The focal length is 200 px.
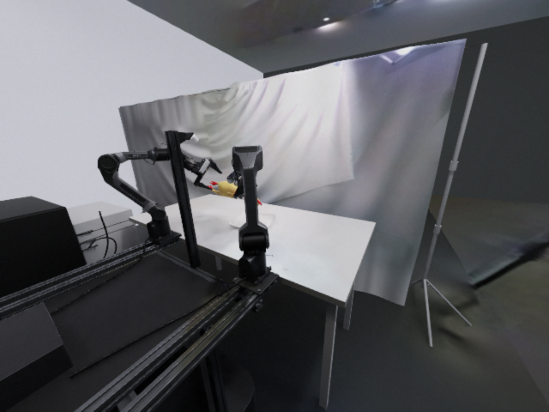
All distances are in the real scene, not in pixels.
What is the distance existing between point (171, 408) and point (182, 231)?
2.318 feet

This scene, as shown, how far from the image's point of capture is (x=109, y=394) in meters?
0.38

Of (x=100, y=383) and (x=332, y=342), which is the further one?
(x=332, y=342)

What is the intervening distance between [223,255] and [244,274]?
241 mm

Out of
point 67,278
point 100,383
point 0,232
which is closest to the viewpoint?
point 100,383

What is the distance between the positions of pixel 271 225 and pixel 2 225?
48.44 inches

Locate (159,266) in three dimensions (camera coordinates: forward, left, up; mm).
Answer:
(828, 481, -252)

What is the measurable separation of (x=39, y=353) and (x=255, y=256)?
0.51m

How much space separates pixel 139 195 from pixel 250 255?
24.61 inches

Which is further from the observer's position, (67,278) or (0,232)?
(0,232)

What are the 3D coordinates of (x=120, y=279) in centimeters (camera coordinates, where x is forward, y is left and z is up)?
(75.6, 58.6, -27.9)

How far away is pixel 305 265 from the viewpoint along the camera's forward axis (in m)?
0.77

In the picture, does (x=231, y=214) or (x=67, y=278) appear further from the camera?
(x=231, y=214)

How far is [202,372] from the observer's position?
0.93 metres

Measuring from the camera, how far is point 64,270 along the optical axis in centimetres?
109.5

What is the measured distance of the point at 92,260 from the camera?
1.24m

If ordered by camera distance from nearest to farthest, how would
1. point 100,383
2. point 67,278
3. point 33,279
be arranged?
point 100,383 < point 67,278 < point 33,279

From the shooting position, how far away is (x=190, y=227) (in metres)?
0.77

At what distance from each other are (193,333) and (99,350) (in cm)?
22.1

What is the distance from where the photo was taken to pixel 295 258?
2.672ft

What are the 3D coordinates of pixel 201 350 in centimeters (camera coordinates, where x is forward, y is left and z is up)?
(45.6, 16.8, -33.2)

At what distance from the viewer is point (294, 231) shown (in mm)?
1062

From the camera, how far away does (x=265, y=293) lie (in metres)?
0.66
